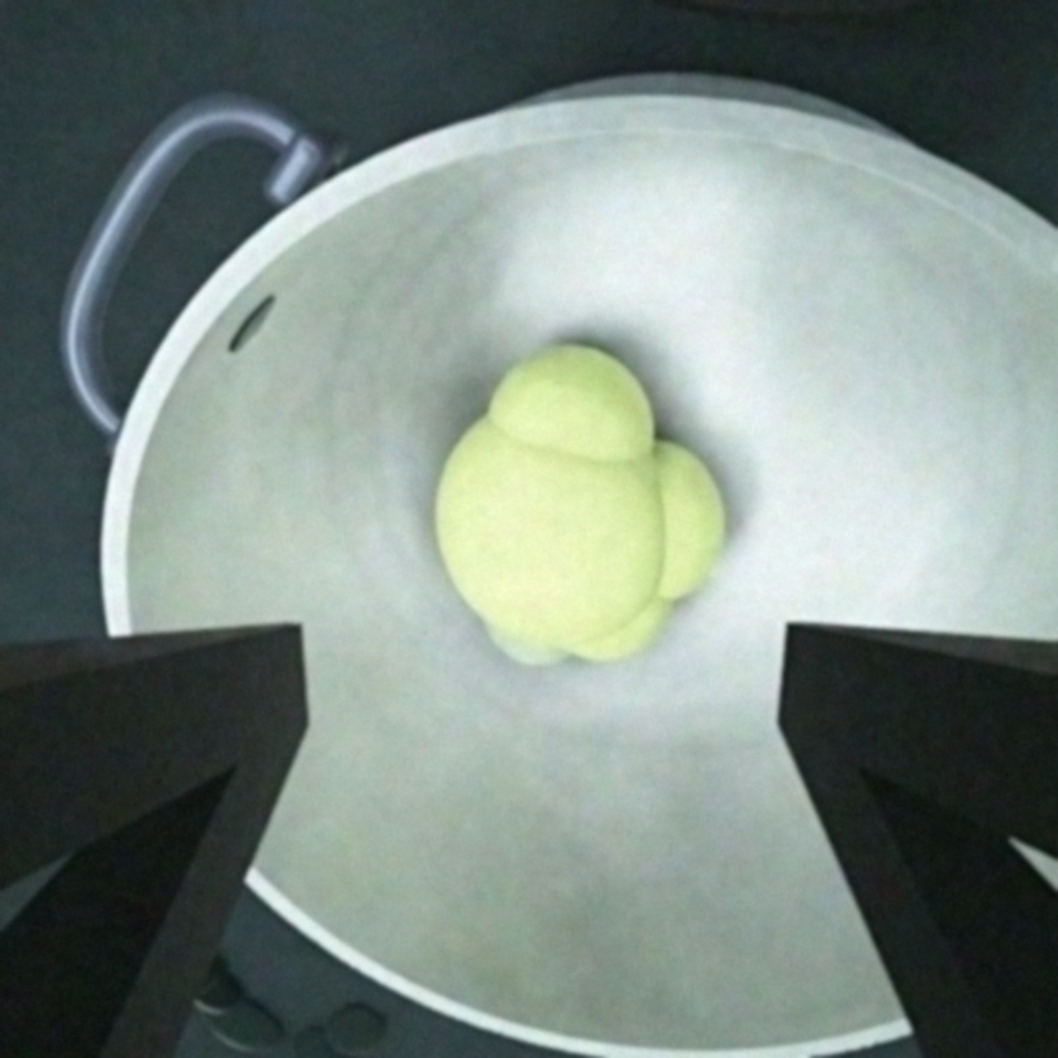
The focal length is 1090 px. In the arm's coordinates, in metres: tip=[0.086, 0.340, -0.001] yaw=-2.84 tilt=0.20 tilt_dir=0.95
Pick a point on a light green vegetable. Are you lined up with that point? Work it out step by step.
Light green vegetable: pixel (615, 541)
Spot straight below the gripper: (602, 423)
Gap right in the image: about 0.003 m
Gap up in the image: about -0.015 m
Image right, in the arm's axes = (cos(yaw), sin(yaw)) = (cos(-2.84), sin(-2.84)) = (-0.955, -0.297)
Image up, in the arm's axes = (-sin(yaw), cos(yaw)) = (0.297, -0.955)
Move = gap right * image right + gap up * image up = 0.003 * (-0.955, -0.297) + (-0.015) * (0.297, -0.955) = (-0.007, 0.013) m
Target = tip + move = (0.086, 0.340) + (-0.007, 0.013) = (0.079, 0.353) m
Length of the move = sqrt((-0.007)^2 + 0.013^2) = 0.015 m
Lined up (within 0.02 m)? 0.015 < 0.02, so yes
